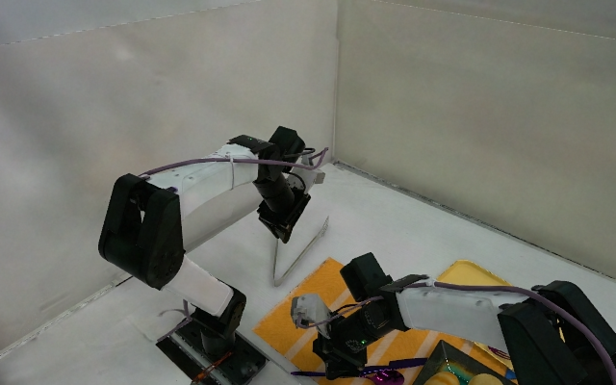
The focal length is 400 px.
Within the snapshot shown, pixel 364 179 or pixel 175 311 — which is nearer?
pixel 175 311

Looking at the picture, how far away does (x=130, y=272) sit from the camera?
50.2cm

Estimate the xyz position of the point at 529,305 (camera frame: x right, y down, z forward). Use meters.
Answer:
(0.209, 0.106, 0.373)

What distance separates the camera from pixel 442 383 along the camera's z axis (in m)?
0.708

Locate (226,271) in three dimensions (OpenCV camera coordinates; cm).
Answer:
(-19.9, 19.5, 97.2)

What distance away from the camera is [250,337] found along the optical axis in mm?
823

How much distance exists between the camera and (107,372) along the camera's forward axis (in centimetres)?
74.7

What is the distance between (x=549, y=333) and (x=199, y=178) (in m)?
0.438

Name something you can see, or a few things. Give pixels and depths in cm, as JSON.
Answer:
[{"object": "dark purple knife", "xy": [416, 361], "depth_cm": 78.7}]

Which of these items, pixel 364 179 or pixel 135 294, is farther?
pixel 364 179

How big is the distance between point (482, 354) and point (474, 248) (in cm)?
33.6

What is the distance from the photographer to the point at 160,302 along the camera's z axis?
88.6 centimetres

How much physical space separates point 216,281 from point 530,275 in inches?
31.23

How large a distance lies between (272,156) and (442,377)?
50.3cm

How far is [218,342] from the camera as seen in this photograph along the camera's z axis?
2.436 ft

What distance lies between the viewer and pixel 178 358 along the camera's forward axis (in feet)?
2.552

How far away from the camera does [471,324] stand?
0.440m

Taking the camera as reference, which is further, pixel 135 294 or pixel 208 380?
pixel 135 294
